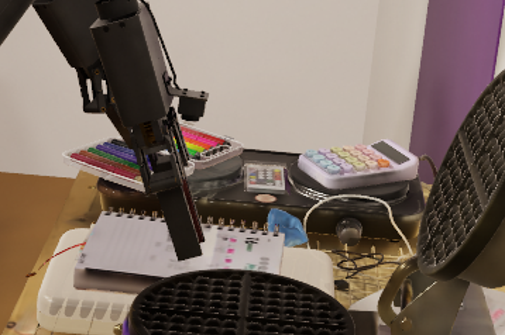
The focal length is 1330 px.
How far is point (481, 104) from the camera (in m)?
1.118
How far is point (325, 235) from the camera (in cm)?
173.4
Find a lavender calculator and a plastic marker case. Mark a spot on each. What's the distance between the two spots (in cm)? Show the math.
Lavender calculator: pixel (359, 159), depth ≈ 177.3 cm
Plastic marker case: pixel (232, 152), depth ≈ 179.1 cm
Gap in the image plane ≈ 17.0 cm
Depth gap = 179.1 - 177.3 = 1.8 cm
Distance = √(gap in the image plane² + depth gap²) = √(17.0² + 1.8²) = 17.1 cm
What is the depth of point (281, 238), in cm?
150.1
